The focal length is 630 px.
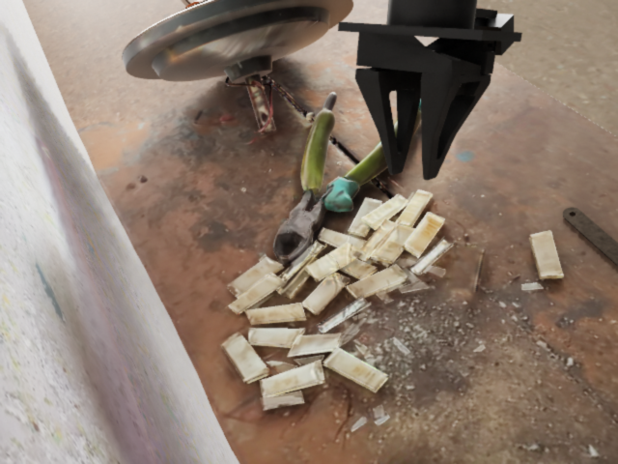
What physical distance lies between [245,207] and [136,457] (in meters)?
0.206

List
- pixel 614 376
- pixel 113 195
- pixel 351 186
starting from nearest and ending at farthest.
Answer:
pixel 614 376
pixel 351 186
pixel 113 195

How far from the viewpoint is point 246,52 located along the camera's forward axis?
1.715 feet

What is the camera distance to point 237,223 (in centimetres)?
50.8

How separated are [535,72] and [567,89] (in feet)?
0.295

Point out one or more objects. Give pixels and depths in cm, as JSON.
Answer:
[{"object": "small cream rectangular strip", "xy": [408, 221], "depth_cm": 45.8}, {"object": "cream insulation strip", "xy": [547, 256], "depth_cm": 40.9}, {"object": "grey fan motor", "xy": [193, 30], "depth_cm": 47.6}, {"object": "green handled pliers", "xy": [298, 221], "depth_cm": 47.5}]

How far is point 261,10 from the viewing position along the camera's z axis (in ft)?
1.561

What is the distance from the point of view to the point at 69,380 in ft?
1.279

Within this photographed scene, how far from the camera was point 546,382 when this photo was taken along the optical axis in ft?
1.176

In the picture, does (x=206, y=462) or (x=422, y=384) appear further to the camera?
(x=206, y=462)

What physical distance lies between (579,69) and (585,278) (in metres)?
1.059

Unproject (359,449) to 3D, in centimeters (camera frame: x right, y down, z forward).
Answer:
(2.9, 12.4, 36.0)

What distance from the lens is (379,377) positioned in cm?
38.2

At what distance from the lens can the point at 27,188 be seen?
55.5 centimetres

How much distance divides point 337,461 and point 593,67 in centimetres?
120.1

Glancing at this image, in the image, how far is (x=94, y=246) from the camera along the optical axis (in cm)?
71.5

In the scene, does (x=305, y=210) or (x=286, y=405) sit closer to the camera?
(x=286, y=405)

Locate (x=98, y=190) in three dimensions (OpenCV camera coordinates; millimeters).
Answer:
(-338, -66, 1006)
